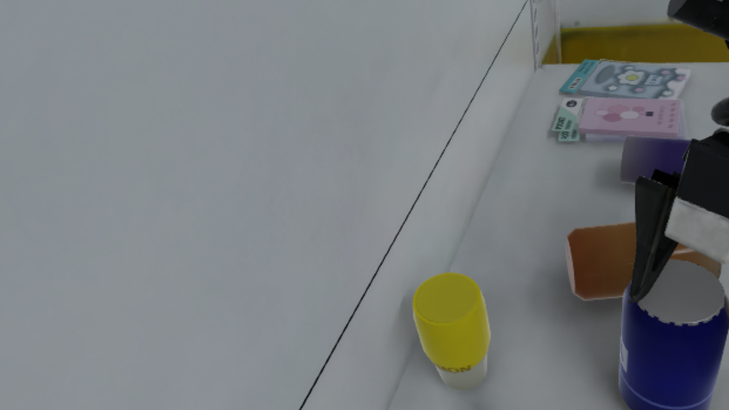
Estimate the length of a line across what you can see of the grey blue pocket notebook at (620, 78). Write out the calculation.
Physical size ≈ 15.4 cm
Edges: (570, 76), (686, 82)
Apparent size = √((686 - 570)² + (82 - 76)²) = 116 px
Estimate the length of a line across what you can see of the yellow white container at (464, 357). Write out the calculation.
Physical size ≈ 5.4 cm
Edges: (420, 341), (488, 321)
Apparent size = √((488 - 420)² + (341 - 321)²) = 71 px
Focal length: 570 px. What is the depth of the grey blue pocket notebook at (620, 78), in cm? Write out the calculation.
Depth = focal length × physical size / apparent size = 570 × 15.4 / 116 = 75.7 cm
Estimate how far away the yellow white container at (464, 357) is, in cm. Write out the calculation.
Depth = focal length × physical size / apparent size = 570 × 5.4 / 71 = 43.4 cm
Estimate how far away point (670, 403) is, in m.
0.386
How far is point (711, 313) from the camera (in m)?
0.342
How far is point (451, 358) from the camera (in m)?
0.429
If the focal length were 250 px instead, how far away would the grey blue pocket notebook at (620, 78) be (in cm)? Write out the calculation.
Depth = focal length × physical size / apparent size = 250 × 15.4 / 116 = 33.2 cm
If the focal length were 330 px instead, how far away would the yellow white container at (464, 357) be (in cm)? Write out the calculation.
Depth = focal length × physical size / apparent size = 330 × 5.4 / 71 = 25.1 cm
